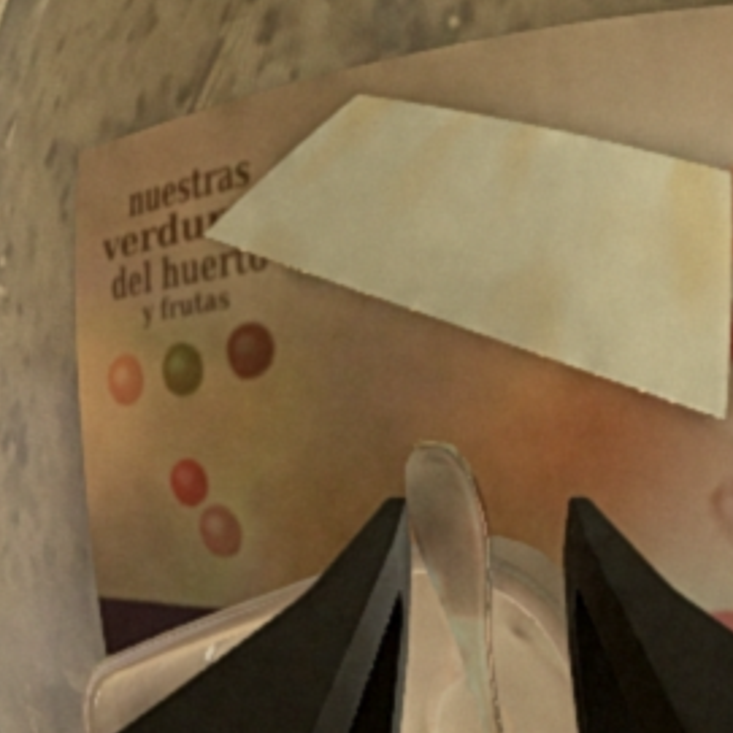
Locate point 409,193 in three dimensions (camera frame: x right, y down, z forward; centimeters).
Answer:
(1.0, -4.4, 17.3)

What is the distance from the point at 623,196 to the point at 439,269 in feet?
0.158

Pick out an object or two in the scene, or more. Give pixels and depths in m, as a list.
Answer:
- flat pale slab [528,239]: 0.161 m
- metal spoon [447,482]: 0.102 m

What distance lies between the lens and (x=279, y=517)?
0.190 meters

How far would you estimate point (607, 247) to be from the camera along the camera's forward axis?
15.3 centimetres

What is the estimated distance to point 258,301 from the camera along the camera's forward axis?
19.4 cm

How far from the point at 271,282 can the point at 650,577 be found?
14.1cm

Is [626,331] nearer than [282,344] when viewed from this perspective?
Yes

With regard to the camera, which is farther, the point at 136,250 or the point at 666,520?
the point at 136,250

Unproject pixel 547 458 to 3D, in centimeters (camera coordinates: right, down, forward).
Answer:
(4.3, 2.2, 16.1)

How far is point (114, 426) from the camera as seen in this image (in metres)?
0.216

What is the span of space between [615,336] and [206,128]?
0.137 metres

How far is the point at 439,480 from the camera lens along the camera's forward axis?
0.102m

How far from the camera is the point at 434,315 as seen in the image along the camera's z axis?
0.170 meters

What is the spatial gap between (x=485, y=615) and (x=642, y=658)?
0.190 ft

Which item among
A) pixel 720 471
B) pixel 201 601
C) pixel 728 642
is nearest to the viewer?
pixel 728 642

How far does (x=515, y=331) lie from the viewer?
6.37 inches

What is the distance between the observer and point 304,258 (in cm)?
18.5
